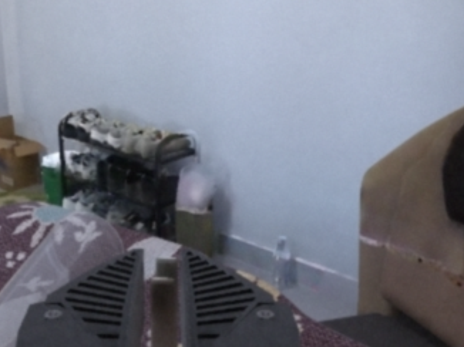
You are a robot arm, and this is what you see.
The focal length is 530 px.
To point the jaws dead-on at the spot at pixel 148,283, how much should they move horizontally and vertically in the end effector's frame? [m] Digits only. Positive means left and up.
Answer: (+0.019, -0.146)
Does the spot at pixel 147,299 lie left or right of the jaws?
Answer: left
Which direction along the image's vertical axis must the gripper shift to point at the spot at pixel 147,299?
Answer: down
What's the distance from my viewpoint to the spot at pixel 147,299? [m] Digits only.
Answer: 0.526
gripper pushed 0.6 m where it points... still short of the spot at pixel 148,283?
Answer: no
